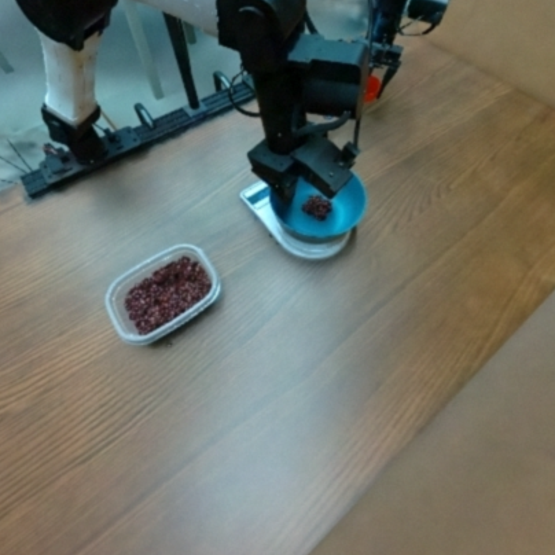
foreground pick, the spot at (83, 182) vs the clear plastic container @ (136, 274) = The clear plastic container @ (136, 274)
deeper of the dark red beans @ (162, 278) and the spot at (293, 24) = The dark red beans @ (162, 278)
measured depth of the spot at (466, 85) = 0.779 meters
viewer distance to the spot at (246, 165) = 0.676 meters
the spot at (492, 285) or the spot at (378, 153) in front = The spot at (492, 285)
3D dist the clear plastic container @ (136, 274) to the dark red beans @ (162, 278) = 0.040 meters
